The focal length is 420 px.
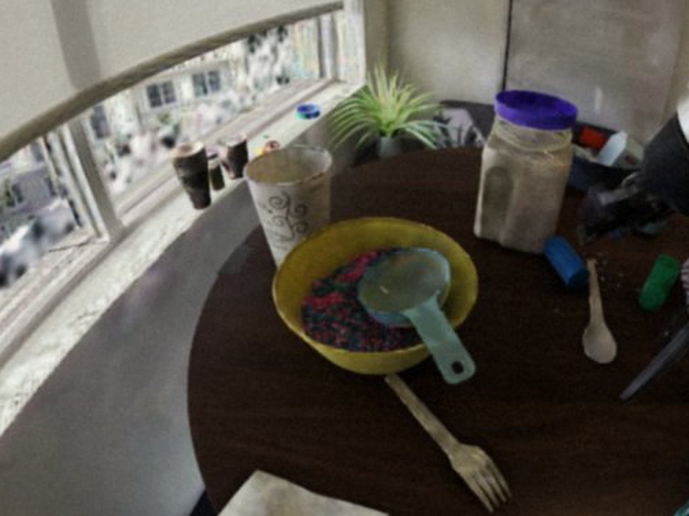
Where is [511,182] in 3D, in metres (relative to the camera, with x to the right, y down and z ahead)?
(0.182, -0.084, 0.428)

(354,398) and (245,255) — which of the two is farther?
(245,255)

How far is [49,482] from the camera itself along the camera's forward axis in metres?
0.596

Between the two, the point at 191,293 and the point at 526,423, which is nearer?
the point at 526,423

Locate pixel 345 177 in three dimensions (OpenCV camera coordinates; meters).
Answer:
(0.001, -0.125, 0.640)

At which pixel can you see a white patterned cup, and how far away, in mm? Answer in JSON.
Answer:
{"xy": [280, 190], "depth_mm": 381}

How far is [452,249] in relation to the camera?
0.383 metres

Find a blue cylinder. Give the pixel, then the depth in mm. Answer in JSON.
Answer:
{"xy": [570, 270], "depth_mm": 398}

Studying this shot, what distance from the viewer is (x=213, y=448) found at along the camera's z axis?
0.305 m

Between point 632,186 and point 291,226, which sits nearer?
point 632,186

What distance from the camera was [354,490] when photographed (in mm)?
270

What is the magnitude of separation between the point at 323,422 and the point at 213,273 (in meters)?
0.797

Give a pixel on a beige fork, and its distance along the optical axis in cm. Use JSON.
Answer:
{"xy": [473, 461], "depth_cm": 26.3}

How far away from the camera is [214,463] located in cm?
29.4

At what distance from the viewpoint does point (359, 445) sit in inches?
11.80

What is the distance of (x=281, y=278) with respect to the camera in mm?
371

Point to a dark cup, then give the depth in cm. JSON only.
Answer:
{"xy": [188, 171], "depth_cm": 89.5}

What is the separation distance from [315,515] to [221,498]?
74mm

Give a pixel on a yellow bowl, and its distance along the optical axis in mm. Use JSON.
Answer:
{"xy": [321, 248], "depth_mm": 416}

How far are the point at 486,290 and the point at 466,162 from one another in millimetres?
311

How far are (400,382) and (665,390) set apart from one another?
0.253m

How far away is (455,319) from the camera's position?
0.345 metres
